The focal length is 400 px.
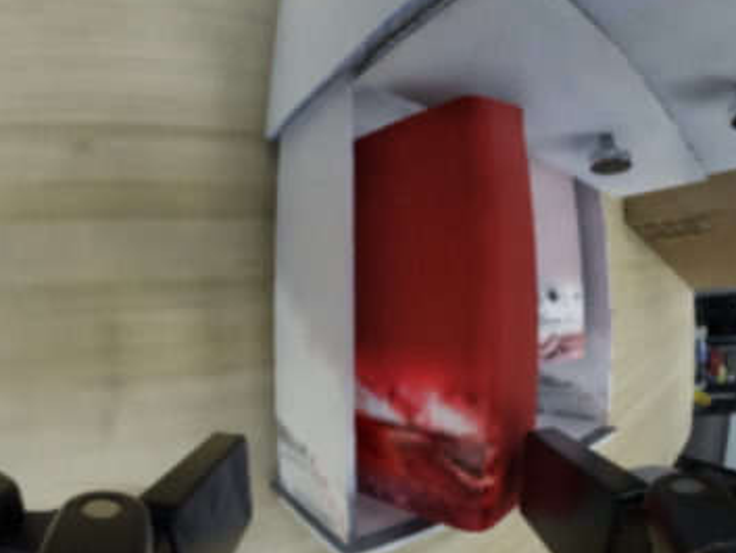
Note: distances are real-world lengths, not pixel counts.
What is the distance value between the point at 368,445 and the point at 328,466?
0.012m

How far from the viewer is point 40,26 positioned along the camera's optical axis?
0.297 feet

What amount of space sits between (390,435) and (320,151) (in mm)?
78

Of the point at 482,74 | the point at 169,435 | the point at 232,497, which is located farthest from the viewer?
the point at 169,435

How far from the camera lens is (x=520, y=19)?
66mm

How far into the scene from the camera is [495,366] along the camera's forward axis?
7.8 centimetres

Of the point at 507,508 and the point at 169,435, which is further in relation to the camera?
the point at 169,435

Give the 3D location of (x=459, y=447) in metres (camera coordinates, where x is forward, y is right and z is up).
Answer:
(0.079, 0.019, -0.036)

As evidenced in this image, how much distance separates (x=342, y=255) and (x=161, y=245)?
0.063 meters

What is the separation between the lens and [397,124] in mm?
98

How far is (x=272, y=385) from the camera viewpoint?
13.3 cm

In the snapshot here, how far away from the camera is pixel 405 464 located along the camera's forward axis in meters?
0.088

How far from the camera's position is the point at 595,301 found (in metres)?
0.185

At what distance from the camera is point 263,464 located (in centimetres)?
12.8

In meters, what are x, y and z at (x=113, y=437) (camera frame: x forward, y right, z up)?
(0.101, -0.079, -0.050)

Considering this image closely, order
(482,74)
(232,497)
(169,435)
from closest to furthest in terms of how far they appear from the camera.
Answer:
(232,497)
(482,74)
(169,435)

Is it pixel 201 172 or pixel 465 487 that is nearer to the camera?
pixel 465 487

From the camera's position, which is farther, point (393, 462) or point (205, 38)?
point (205, 38)

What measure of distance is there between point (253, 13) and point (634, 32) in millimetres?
141

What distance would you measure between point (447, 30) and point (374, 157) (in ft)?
0.131

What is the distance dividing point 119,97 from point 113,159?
2.3cm

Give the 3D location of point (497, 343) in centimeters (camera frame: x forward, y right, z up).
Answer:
(7.8, 2.6, -1.4)

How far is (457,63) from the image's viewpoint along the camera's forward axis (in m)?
0.084
